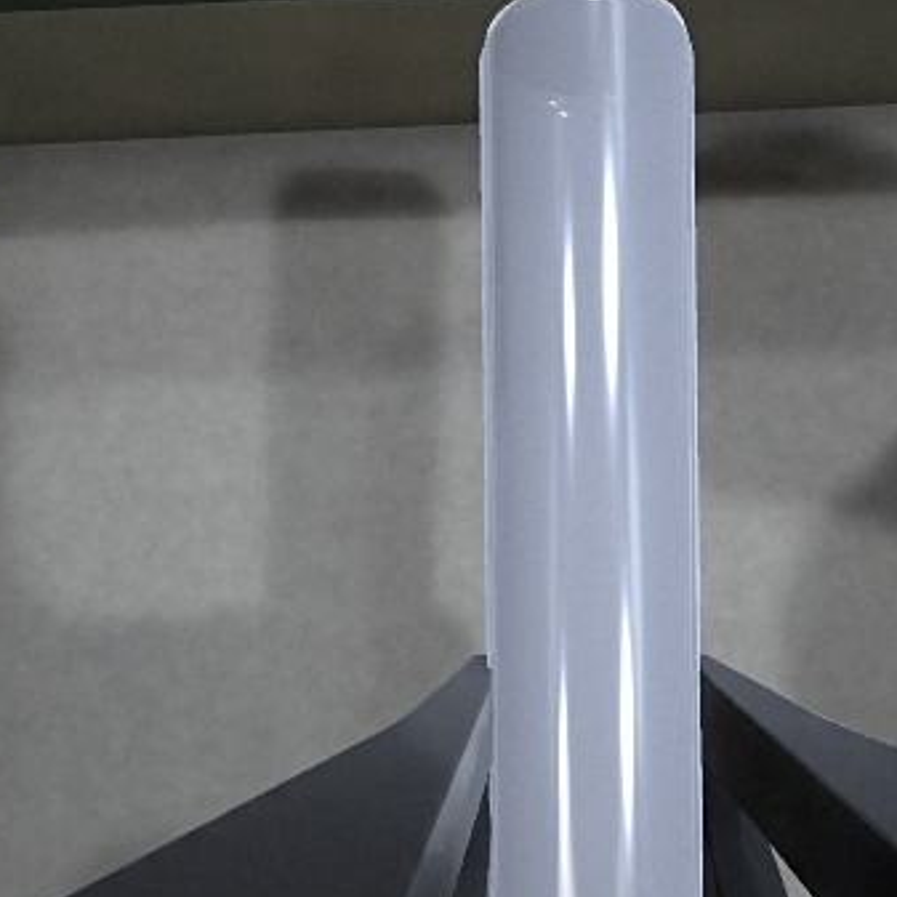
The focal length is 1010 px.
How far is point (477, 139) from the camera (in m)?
0.189
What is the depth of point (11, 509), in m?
0.180
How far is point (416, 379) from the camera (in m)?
0.183
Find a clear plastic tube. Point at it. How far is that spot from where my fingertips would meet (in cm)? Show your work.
Where the fingertips would meet: at (589, 699), depth: about 12.6 cm
Clear plastic tube: at (592, 815), depth: about 10.3 cm
Forward = object depth - fingertip depth = 10.3 - 12.6 = -2.3 cm
Right of the fingertips: about -0.1 cm
Down from the fingertips: about 0.7 cm
Straight-line distance = sqrt(forward^2 + right^2 + down^2) = sqrt((-2.3)^2 + (-0.1)^2 + 0.7^2) = 2.4 cm
